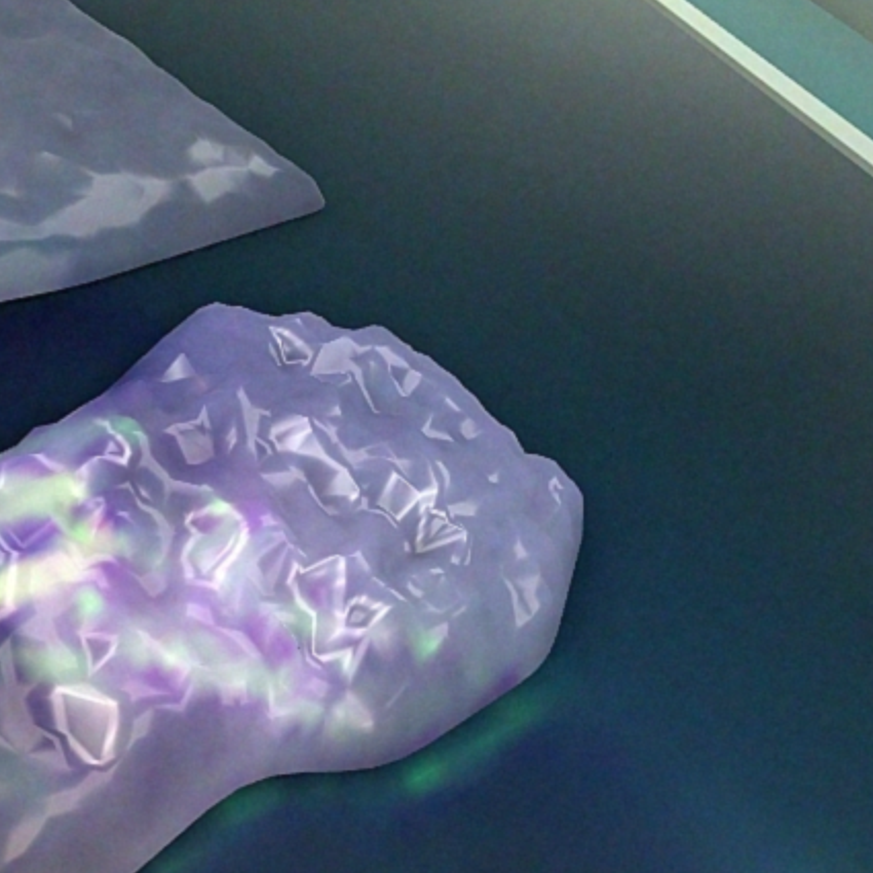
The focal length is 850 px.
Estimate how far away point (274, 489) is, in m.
0.129
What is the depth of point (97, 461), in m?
0.118
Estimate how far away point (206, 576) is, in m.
0.115
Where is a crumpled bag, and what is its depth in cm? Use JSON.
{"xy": [208, 498], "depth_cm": 12.2}
